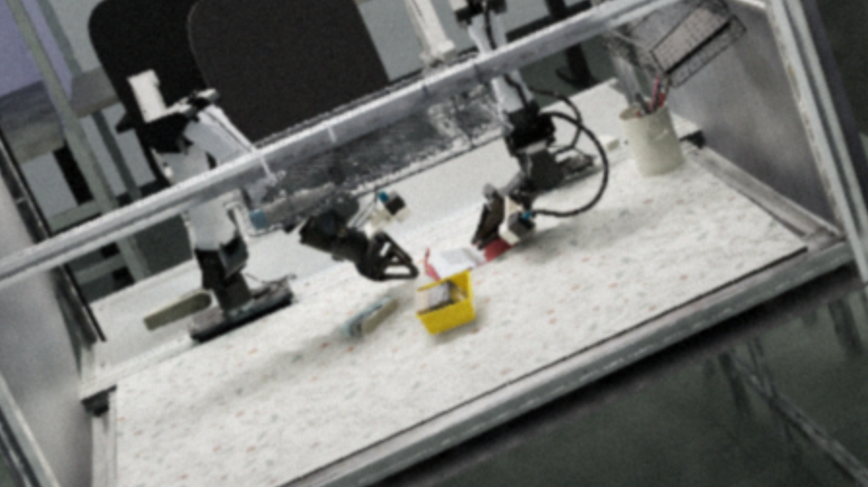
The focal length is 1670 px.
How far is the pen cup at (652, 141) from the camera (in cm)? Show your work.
True size ≈ 11.4 cm
Endpoints: (644, 116), (664, 174)
Size in pixels = sqrt((664 - 644)^2 + (174 - 116)^2) = 61 px
Depth = focal length * true size / size in pixels = 1670 * 11.4 / 61 = 312.1 cm
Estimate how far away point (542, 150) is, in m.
2.84
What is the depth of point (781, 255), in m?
2.51
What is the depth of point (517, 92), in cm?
290.4
